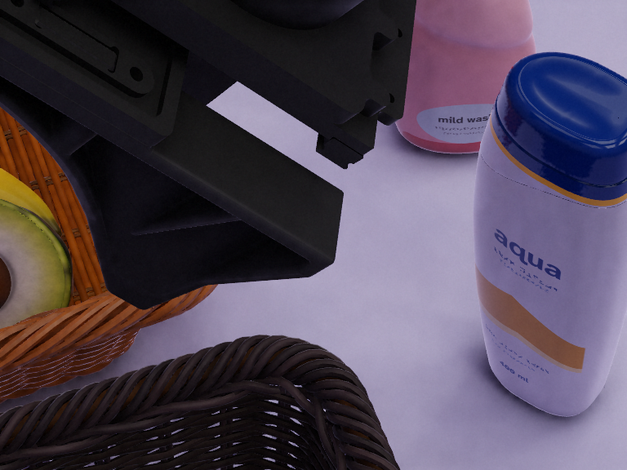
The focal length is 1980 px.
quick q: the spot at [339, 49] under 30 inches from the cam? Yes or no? yes
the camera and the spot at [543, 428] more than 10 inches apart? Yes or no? yes
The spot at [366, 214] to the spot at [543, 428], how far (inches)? around 4.5 inches
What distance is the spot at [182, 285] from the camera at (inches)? around 19.0 inches
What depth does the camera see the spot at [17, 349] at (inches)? around 25.6 inches
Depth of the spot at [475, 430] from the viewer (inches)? around 27.9 inches
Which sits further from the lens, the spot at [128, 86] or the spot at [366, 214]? the spot at [366, 214]
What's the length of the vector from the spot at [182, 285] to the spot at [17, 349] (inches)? around 7.1 inches
